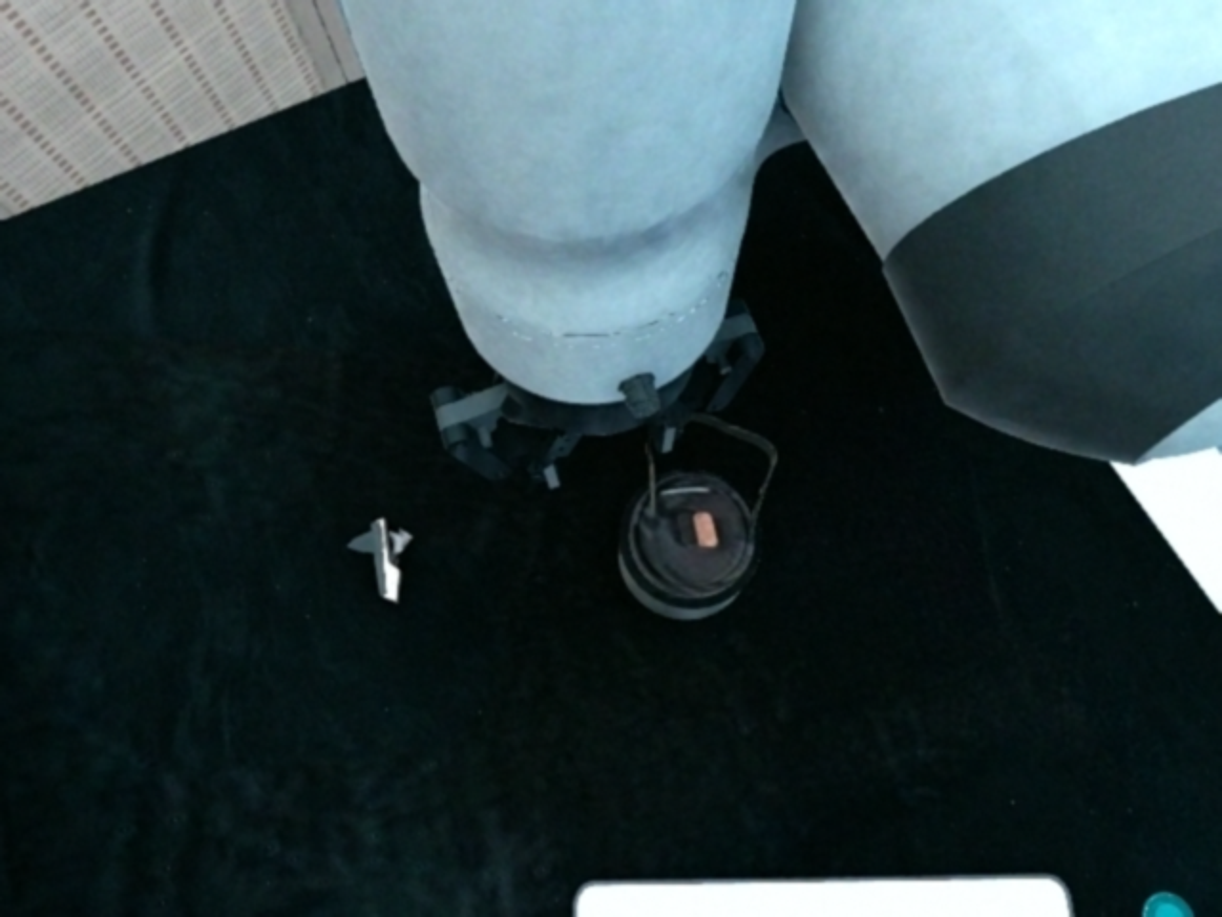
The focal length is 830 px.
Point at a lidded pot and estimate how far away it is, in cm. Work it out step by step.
Location: (674, 604)
Edge pixels: (632, 498), (761, 537)
Size in the image = √((761 - 632)² + (537 - 498)²) = 135 px
Real size ≈ 8.6 cm
Depth = focal length · real size / size in the image = 830 · 8.6 / 135 = 52.9 cm
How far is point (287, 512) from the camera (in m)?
0.59
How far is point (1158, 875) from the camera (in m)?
0.52
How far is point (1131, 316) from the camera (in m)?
0.12
